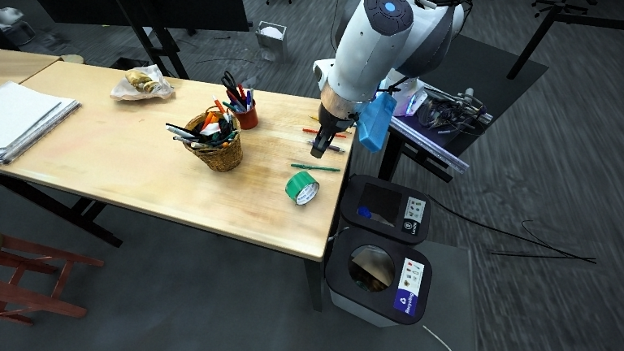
Of the landfill waste bin at 405,207 and the brown wicker basket at 227,160, the more remote from the camera is the landfill waste bin.
The estimated depth of the point at 354,150 from the camera is 7 feet.
Checking the recycling bin at 415,283 against the point at 158,236, the farther from the camera turns out to be the point at 158,236.
Comparing how far the point at 274,151 and the point at 80,202 are from the camera, the nearer is the point at 274,151.
